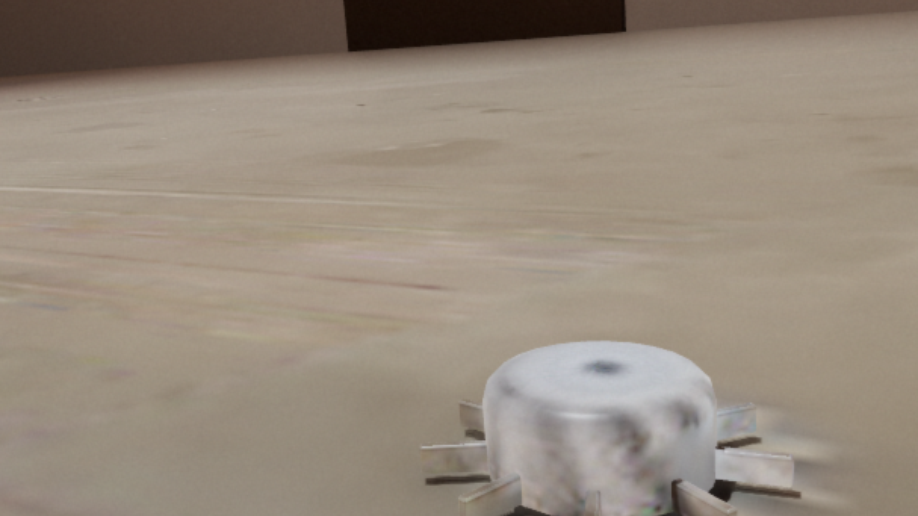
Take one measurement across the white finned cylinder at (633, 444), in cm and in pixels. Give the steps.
True size: about 5.8 cm
Opposite edges: (422, 473), (755, 428)
Size in the image = sqrt((755 - 422)^2 + (473 - 428)^2) = 336 px
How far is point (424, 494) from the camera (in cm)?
15.7
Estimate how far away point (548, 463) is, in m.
0.142
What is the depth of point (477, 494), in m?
0.142
